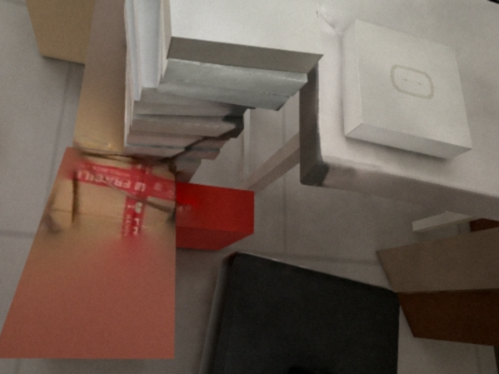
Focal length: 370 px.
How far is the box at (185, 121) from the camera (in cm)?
63.6
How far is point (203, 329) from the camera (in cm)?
116.8
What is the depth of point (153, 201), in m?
0.761
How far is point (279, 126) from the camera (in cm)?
144.8
